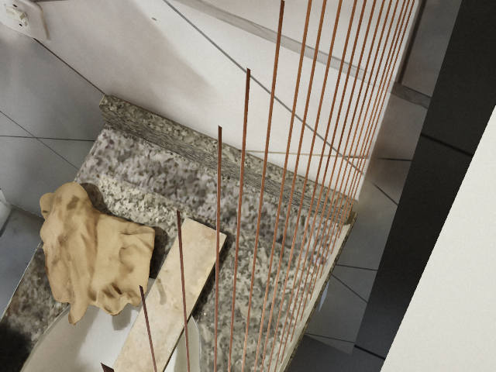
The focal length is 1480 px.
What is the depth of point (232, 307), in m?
1.020
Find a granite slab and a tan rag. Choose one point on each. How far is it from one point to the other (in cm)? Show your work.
Granite slab: at (157, 125), depth: about 225.0 cm
Tan rag: at (84, 263), depth: about 220.2 cm
Offset in the image plane: about 23.3 cm
Depth offset = 225.0 - 220.2 = 4.8 cm
Straight-line distance = sqrt(offset in the image plane^2 + depth offset^2) = sqrt(23.3^2 + 4.8^2) = 23.8 cm
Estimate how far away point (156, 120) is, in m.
2.253
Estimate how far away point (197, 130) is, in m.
2.256
